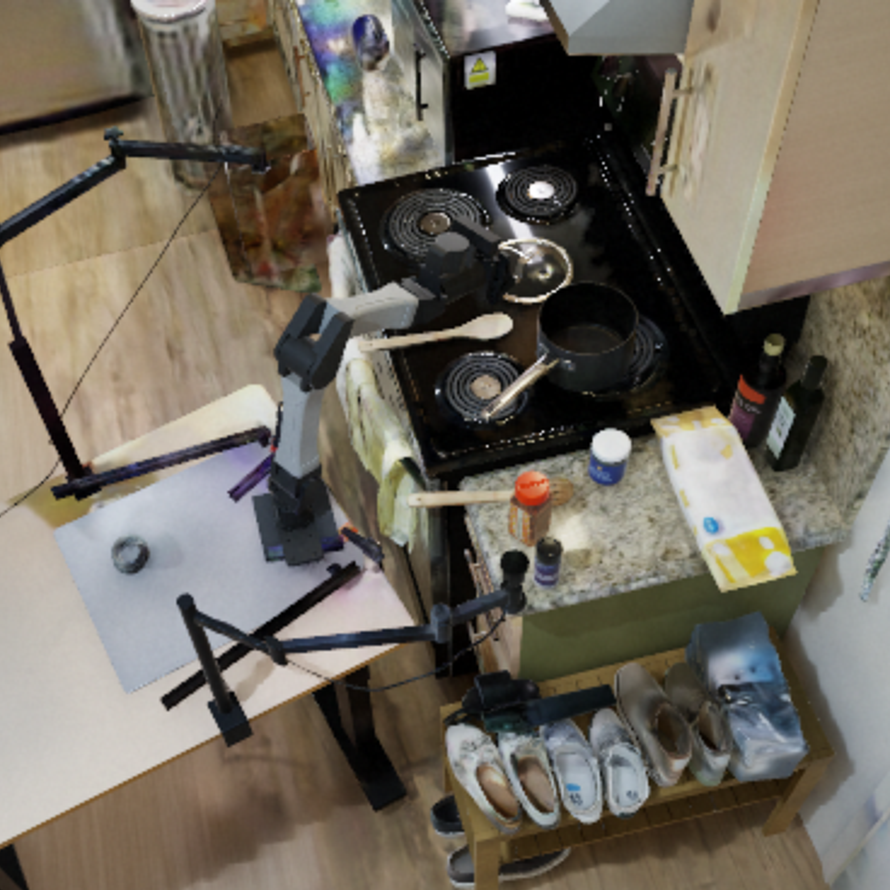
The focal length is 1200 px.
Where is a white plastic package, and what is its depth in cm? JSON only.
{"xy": [726, 521], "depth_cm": 202.5}
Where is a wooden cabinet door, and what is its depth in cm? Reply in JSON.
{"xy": [738, 148], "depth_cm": 143.3}
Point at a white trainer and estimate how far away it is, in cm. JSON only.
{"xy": [625, 801], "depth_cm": 223.2}
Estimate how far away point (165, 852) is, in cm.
276.0
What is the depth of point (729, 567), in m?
2.004
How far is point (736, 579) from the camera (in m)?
2.005
